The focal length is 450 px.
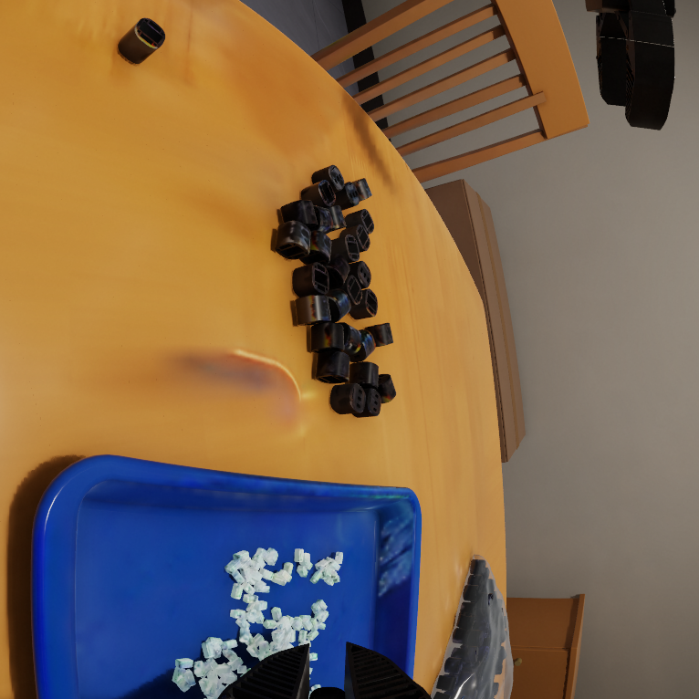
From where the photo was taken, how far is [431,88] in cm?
77.2

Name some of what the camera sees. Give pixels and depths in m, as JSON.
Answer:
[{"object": "black housing", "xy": [328, 696], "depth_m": 0.133}, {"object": "wooden chair", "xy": [558, 95], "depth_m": 0.736}]

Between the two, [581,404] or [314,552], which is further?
[581,404]

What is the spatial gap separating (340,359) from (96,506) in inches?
5.31

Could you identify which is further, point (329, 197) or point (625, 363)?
point (625, 363)

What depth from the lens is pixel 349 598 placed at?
21.7 cm

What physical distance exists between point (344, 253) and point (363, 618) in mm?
210

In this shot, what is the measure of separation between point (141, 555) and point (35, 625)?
0.172 feet

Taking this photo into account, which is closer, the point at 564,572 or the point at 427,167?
the point at 427,167

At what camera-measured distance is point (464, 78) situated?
0.75 m

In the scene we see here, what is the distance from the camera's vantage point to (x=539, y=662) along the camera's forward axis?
1.29 metres

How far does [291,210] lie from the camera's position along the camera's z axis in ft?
0.69

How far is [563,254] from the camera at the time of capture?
5.624 feet

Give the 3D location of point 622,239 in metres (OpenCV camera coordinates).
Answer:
(1.133, -0.459, 1.578)

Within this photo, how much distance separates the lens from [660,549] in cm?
144.5

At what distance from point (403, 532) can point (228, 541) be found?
12.1 cm

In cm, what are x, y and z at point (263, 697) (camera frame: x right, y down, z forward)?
(-2.6, 10.6, 10.5)

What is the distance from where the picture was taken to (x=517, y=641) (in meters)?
1.39
